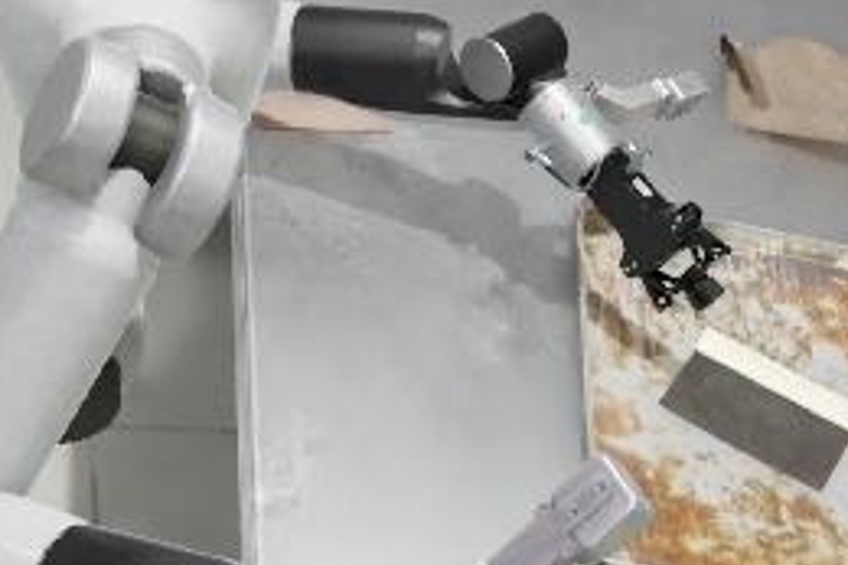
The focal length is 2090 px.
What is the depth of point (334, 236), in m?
1.850
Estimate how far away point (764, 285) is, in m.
1.881
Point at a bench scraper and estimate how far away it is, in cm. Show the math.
Pixel: (748, 396)
Opposite edges: (682, 367), (844, 452)
Apparent size = sqrt((844 - 682)^2 + (452 - 367)^2) = 183 px
Real size: about 14.6 cm
Depth = focal length * real size / apparent size = 2090 * 14.6 / 183 = 166.7 cm
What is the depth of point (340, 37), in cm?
180.9
